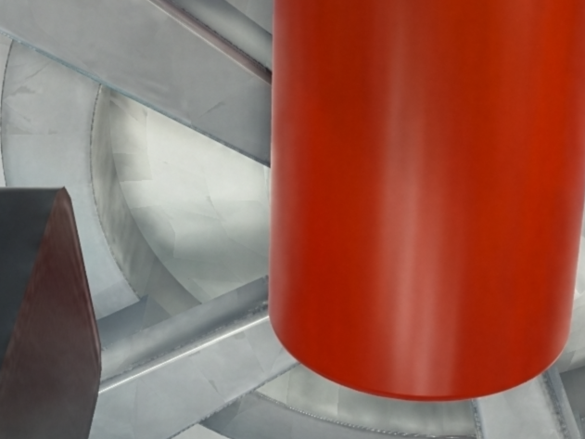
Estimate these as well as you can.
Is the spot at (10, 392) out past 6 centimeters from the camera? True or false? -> True
